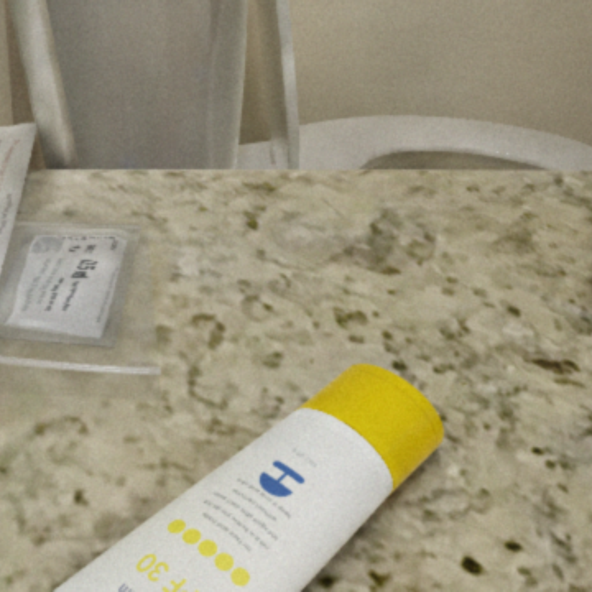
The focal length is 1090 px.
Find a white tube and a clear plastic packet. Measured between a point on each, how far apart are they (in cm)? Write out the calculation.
White tube: at (285, 481), depth ≈ 33.7 cm
Clear plastic packet: at (91, 268), depth ≈ 46.0 cm
Offset across the image ≈ 10.0 cm
Depth offset = 46.0 - 33.7 = 12.3 cm
Straight-line distance = sqrt(offset across the image^2 + depth offset^2) = sqrt(10.0^2 + 12.3^2) = 15.9 cm
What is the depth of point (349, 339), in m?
0.436
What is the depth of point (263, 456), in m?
0.347
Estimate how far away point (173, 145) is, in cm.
107.2
